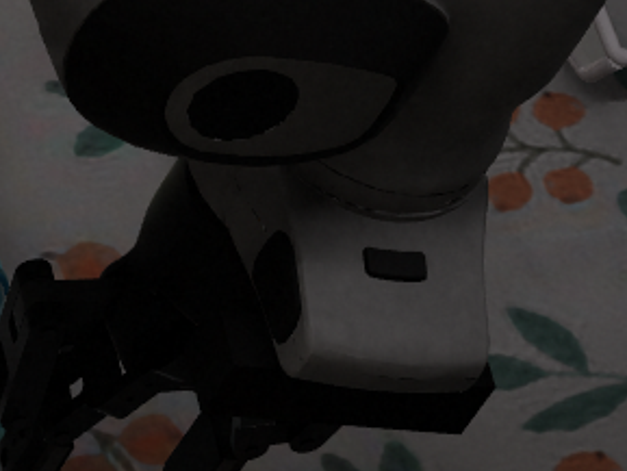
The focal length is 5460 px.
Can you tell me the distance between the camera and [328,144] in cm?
158.5

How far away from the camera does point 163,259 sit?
1.700m

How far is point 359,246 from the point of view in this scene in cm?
163.9

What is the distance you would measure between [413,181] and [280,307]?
0.055m

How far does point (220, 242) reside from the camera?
1679 millimetres

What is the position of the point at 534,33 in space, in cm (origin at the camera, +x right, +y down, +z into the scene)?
(6.4, -5.9, 159.2)

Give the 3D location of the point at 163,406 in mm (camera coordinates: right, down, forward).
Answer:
(-53, 61, 1935)

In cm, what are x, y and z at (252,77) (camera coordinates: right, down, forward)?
(-1.7, -4.5, 154.8)

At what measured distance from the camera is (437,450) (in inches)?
76.42

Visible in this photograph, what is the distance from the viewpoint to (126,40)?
5.047 ft

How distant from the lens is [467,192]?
5.449 feet

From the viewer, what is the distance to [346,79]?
1560 mm

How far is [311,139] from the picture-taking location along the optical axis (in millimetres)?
1580
